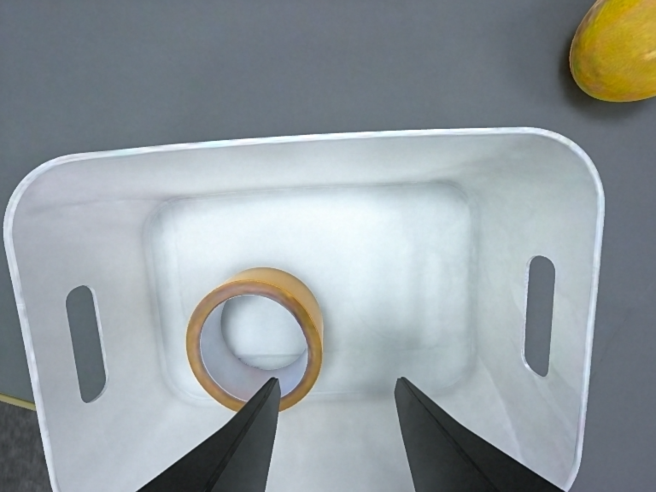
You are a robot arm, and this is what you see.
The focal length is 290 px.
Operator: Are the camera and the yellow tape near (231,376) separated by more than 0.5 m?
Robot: no
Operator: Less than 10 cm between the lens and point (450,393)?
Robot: no
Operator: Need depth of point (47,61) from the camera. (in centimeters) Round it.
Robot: roughly 21 cm
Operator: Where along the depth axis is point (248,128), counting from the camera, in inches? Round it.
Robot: roughly 9 in
